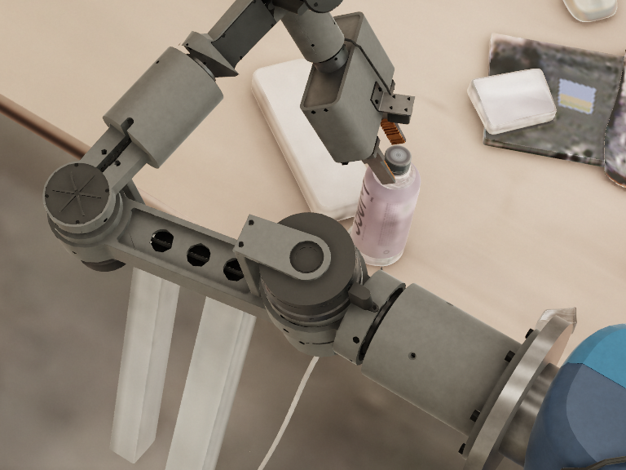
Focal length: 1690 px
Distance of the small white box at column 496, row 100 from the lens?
2.09 metres
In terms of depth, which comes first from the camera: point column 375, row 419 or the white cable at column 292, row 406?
The white cable at column 292, row 406
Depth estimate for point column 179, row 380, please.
2.72 metres
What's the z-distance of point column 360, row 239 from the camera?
1.94 metres
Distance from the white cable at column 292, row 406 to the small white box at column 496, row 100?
0.45 metres
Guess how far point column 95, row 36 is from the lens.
2.13 metres
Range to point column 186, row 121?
1.57 metres
